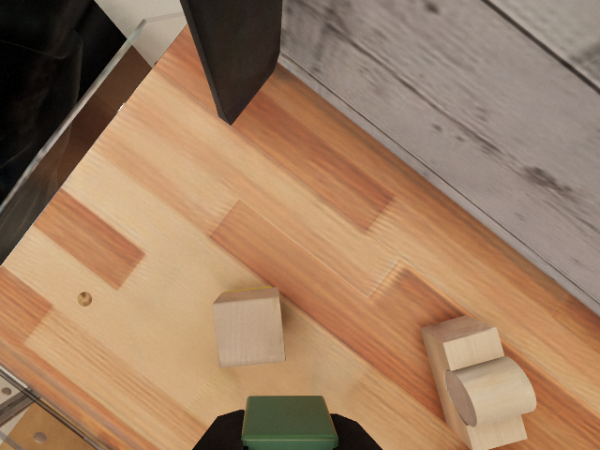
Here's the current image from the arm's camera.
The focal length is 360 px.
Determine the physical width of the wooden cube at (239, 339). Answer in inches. around 1.2 in
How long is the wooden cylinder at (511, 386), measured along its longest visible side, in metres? around 0.039 m
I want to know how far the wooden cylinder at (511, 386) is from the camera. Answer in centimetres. around 17.4 cm
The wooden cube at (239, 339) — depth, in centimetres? around 15.8 cm
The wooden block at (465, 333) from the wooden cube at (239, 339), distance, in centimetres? around 12.1 cm
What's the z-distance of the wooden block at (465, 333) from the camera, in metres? around 0.190 m
